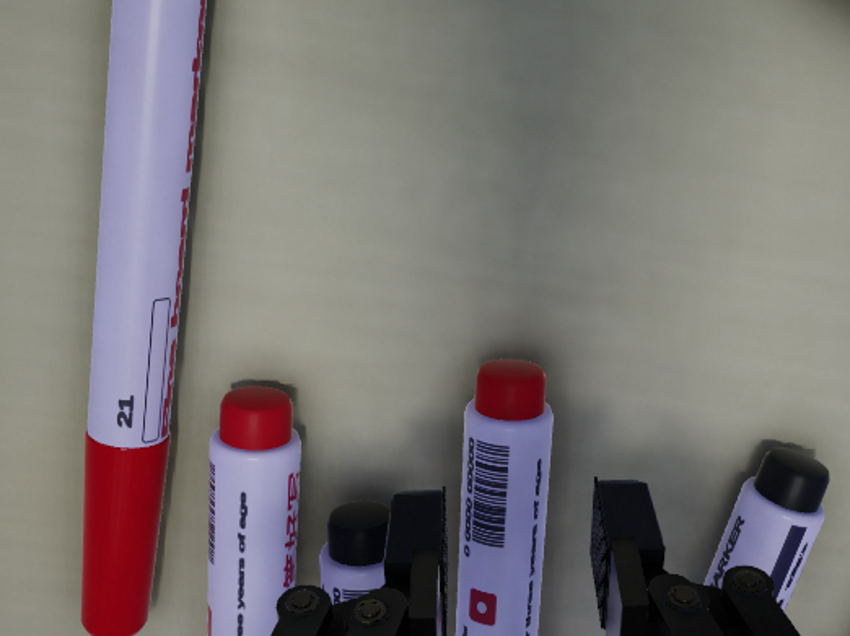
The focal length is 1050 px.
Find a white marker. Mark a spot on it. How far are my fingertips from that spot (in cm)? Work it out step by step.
Where the fingertips would meet: pixel (519, 512), depth ≈ 17.8 cm
White marker: pixel (497, 583), depth ≈ 20.4 cm
Ahead = object depth − fingertip depth = 20.4 − 17.8 = 2.6 cm
Right of the fingertips ≈ -0.4 cm
Down from the fingertips ≈ 1.8 cm
Total distance = √(ahead² + right² + down²) = √(2.6² + (-0.4)² + 1.8²) = 3.2 cm
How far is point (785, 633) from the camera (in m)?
0.14
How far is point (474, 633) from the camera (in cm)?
20.9
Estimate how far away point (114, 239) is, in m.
0.18
